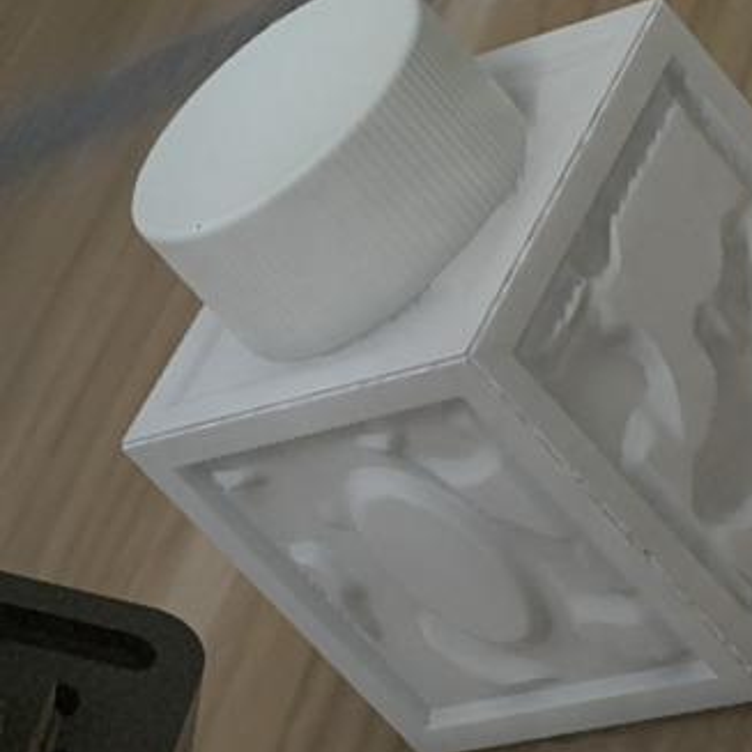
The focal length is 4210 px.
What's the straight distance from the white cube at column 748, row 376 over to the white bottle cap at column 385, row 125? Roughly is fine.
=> 5 centimeters
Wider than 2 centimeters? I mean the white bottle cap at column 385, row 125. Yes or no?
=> yes
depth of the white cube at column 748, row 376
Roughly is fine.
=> 43 centimeters
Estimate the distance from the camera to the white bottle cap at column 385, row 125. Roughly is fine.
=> 41 centimeters
